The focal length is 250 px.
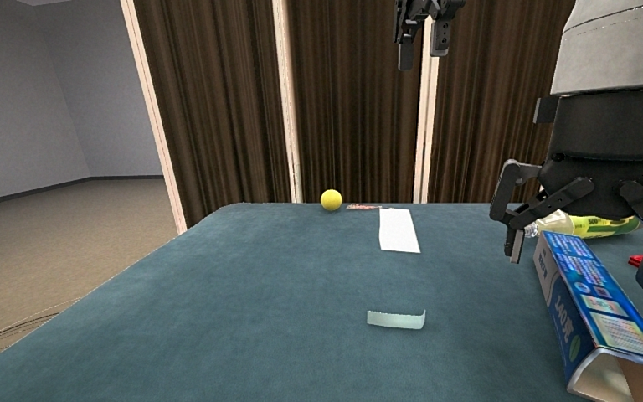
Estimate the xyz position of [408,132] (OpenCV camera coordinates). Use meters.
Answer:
(0.345, -0.271, 1.003)

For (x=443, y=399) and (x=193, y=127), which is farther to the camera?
(x=193, y=127)

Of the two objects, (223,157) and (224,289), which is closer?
(224,289)

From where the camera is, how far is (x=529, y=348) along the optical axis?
248 millimetres

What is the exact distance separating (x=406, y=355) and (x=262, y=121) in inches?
41.79

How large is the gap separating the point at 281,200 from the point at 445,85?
85.2 centimetres

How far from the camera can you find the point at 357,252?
0.442 metres

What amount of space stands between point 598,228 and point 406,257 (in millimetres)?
315

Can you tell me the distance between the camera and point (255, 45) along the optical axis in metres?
1.032

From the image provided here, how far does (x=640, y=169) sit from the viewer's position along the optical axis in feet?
0.636

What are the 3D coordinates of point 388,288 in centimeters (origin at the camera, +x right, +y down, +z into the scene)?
(9.1, 12.0, 34.6)

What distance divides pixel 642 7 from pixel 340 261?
14.95 inches

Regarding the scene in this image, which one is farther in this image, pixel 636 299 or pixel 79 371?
pixel 636 299

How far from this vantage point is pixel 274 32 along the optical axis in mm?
1062

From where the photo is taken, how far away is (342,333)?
277 millimetres

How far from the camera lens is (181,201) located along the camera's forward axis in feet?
3.264

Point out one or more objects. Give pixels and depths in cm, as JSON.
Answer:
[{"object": "white bookmark", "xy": [397, 234], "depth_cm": 49.4}]

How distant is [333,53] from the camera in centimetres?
102.1
